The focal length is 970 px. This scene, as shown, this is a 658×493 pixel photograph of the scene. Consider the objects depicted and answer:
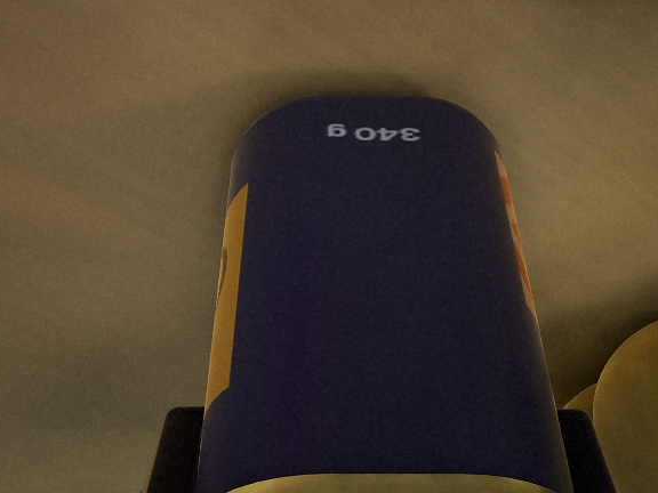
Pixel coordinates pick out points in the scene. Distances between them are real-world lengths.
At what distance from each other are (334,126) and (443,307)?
0.145ft

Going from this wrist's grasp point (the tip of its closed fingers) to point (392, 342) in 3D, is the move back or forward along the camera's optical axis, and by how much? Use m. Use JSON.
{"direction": "back", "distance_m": 0.031}

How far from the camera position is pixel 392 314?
0.140m

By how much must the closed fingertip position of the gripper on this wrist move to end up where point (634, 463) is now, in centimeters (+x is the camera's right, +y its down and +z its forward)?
(6.0, 1.5, 4.7)

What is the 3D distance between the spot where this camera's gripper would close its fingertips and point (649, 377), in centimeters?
8.2

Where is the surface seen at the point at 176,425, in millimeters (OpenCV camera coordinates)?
(-24, 28, 153)

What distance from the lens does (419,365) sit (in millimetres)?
134

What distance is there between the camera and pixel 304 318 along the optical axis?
0.140m

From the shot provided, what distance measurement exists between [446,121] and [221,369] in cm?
6.1

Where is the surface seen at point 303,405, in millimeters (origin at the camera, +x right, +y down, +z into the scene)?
(-3, 21, 130)

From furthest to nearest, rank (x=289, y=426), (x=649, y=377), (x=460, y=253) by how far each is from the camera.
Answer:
(x=649, y=377) > (x=460, y=253) > (x=289, y=426)

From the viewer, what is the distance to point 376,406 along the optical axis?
0.129 metres

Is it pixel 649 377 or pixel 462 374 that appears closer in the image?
pixel 462 374

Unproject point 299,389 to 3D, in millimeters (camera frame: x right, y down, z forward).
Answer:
(-4, 19, 132)

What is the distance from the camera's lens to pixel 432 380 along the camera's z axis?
0.132m

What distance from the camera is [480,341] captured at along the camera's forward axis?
138 mm

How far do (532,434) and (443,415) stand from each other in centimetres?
1.3

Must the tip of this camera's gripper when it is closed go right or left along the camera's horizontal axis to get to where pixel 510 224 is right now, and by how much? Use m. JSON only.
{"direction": "right", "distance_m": 0.022}

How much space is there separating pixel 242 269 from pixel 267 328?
1.6 cm

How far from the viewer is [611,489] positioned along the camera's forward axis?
0.460ft

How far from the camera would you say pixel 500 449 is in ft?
0.413

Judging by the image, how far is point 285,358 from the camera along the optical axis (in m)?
0.136

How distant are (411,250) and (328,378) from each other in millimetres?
27

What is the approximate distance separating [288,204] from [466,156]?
3.3 centimetres

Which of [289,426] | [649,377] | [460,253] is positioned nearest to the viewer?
[289,426]

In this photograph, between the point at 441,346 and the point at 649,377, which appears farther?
the point at 649,377

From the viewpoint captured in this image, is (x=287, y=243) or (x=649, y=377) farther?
(x=649, y=377)
